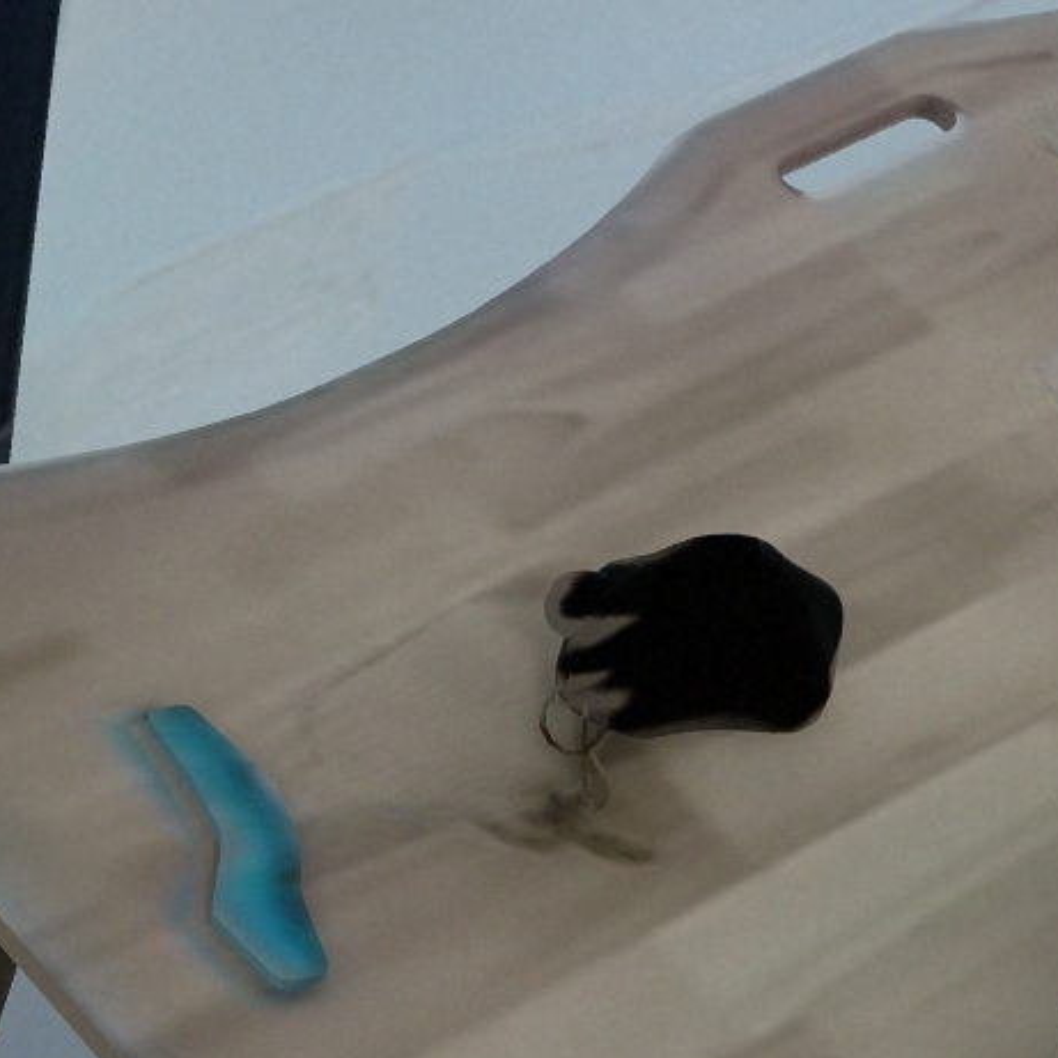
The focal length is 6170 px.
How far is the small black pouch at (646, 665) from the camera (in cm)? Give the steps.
Actual size ≈ 15.6 cm
Endpoints: (541, 707), (834, 590)
Size in the image = sqrt((834 - 541)^2 + (707 - 590)^2) = 315 px
Depth = focal length * actual size / size in the image = 6170 * 15.6 / 315 = 305.6 cm
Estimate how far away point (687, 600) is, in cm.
298.9
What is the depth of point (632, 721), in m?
3.014
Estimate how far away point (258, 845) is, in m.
2.930
